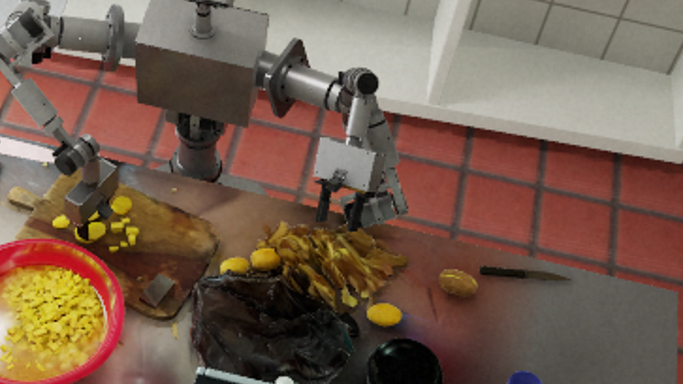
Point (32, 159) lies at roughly 303 cm from the camera.
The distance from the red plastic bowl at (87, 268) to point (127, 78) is 177 cm.
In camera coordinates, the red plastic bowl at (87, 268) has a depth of 275 cm.
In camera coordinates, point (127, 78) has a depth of 440 cm.
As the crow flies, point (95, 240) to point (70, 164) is 35 cm.
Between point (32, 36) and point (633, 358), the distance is 159 cm.
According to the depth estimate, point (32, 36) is 251 cm from the camera.
